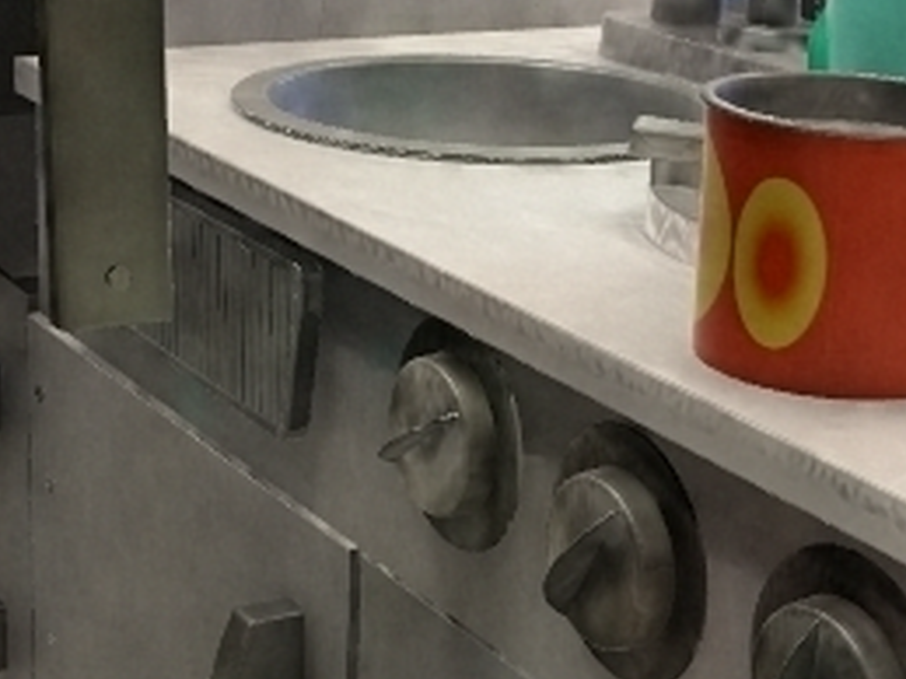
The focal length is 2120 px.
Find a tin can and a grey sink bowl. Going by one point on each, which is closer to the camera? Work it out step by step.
Tin can: at (823, 246), depth ≈ 42.9 cm
Grey sink bowl: at (494, 117), depth ≈ 76.8 cm
Depths: 42.9 < 76.8
Closer: tin can
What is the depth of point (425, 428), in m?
0.511
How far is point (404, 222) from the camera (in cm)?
55.2
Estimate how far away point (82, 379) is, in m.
0.718
